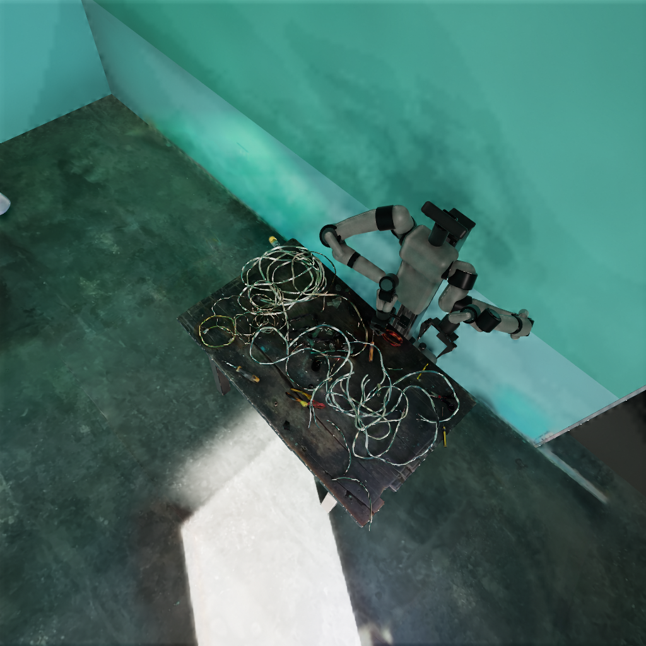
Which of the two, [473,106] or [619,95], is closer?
[619,95]

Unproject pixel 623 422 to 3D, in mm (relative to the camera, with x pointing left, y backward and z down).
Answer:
(-1774, -2780, 590)

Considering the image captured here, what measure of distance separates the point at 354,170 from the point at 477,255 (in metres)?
0.722

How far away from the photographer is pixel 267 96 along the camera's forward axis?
7.889ft

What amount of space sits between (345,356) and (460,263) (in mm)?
610

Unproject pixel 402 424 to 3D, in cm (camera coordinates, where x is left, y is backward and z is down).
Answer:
(-31.7, -187.0, 40.4)

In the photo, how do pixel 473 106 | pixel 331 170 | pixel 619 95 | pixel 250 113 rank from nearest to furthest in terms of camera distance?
pixel 619 95
pixel 473 106
pixel 331 170
pixel 250 113

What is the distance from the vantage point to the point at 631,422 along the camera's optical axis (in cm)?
278.6

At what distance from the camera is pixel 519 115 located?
1.550 metres

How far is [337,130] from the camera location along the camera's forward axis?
2.200m

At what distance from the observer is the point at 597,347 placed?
1.909m

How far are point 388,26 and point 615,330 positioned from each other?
1407 mm

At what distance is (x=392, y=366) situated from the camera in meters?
1.990

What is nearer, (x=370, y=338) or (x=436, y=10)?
(x=436, y=10)

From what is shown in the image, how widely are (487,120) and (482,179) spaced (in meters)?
0.228

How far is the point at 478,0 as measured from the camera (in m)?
1.422

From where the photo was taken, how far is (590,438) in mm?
2713
